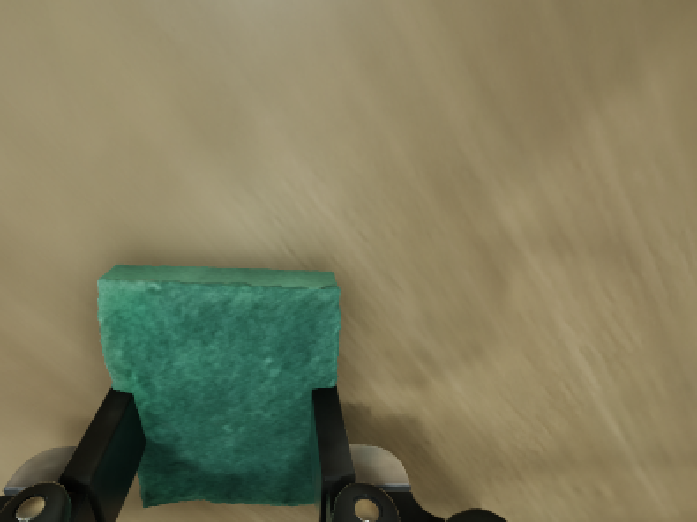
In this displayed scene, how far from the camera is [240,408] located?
95 millimetres

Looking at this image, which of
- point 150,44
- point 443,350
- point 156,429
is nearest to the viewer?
point 150,44

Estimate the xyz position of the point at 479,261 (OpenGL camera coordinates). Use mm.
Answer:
(32, -1, -106)

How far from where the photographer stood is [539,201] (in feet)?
0.337

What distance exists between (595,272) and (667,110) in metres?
0.040

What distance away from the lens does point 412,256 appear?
0.102 m

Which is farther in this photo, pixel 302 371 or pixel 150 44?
pixel 302 371

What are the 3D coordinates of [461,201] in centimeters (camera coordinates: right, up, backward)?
(2.6, 1.4, -9.9)

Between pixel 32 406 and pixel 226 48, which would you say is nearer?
pixel 226 48

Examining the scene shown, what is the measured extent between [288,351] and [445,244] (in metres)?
0.049

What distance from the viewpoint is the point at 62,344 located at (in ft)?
0.304

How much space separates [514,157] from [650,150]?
31 mm

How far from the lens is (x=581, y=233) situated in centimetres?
10.8

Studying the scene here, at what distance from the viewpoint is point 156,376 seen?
8.5cm

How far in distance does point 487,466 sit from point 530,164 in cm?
10.6

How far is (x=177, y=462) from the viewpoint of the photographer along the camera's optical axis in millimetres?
103

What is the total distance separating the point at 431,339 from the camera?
11.4 centimetres
